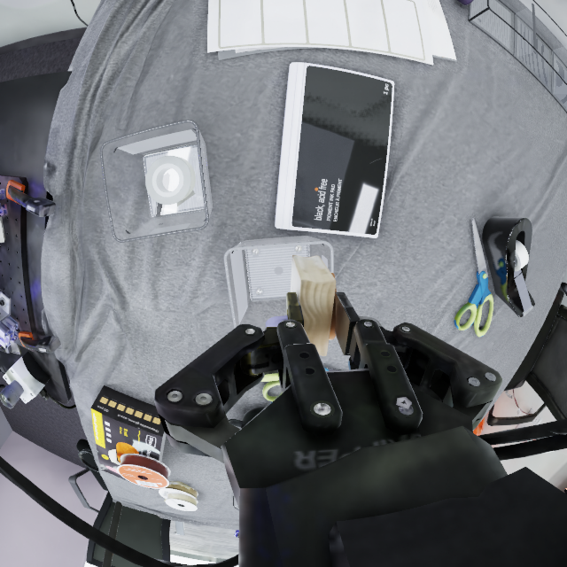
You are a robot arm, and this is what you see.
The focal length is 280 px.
### Measure how far the white tape roll located at (173,196) and the clear box located at (128,172) are from each other.
around 58 mm

### What's the distance to the black tape dispenser located at (499,240) from the camera position?
around 291 mm

### Check: the white tape roll located at (173,196) nearer than 200 mm to camera? Reply YES or NO.
NO

### which is deeper the surface at (366,117) or the surface at (392,198)
the surface at (392,198)

### So how much further back is the surface at (304,146) than the surface at (382,346), then?
around 167 mm

### Estimate the distance from the camera to the clear box located at (128,172).
around 248 mm

